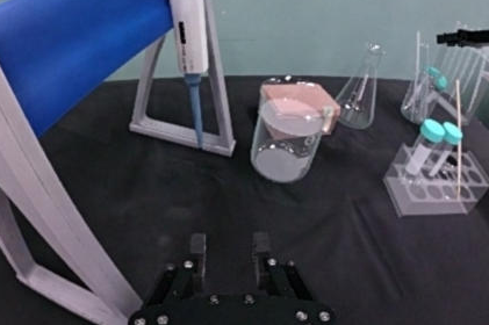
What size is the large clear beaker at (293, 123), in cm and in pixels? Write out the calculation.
Real size ~ 14.0 cm
Endpoints: (284, 183), (300, 78)
Apparent size = sqrt((300 - 284)**2 + (183 - 78)**2) = 106 px
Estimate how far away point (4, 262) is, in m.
0.27
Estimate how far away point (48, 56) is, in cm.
14.0
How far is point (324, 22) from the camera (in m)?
0.88
